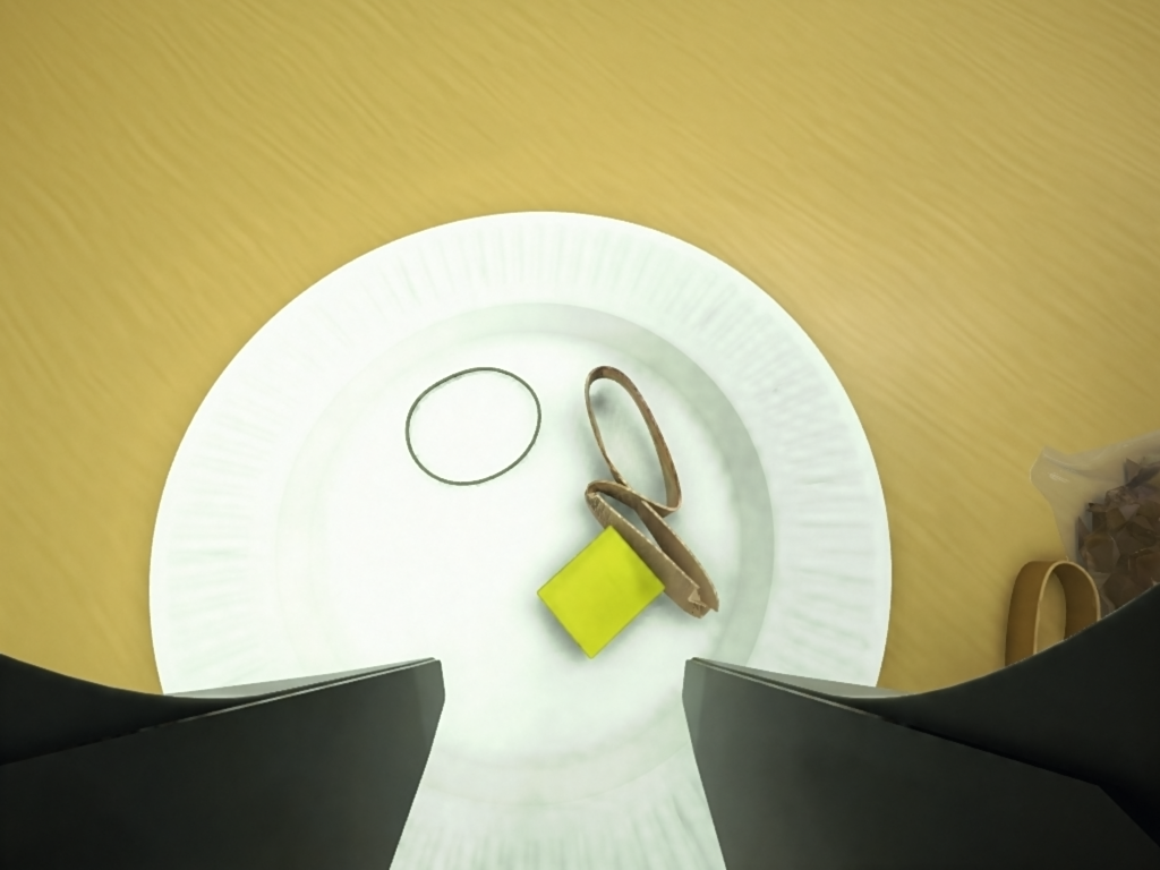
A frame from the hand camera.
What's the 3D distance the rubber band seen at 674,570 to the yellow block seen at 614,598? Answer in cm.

~2.1 centimeters

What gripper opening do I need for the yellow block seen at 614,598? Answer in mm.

~32 millimeters

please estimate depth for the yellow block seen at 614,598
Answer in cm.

~15.7 centimeters

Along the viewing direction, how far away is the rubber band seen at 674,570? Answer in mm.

~157 millimeters

